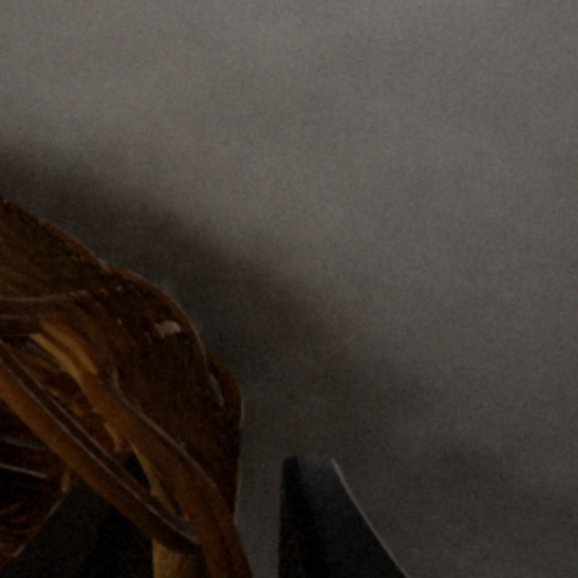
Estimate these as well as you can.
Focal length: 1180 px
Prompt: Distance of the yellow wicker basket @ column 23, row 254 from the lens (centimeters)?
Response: 12.4

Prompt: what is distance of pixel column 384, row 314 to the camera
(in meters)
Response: 0.157

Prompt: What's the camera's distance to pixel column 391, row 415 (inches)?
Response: 6.4

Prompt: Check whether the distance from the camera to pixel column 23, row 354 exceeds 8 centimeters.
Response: yes

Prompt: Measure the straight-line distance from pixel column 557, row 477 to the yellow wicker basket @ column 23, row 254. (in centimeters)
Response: 7.8

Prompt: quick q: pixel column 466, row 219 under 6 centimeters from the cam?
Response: no

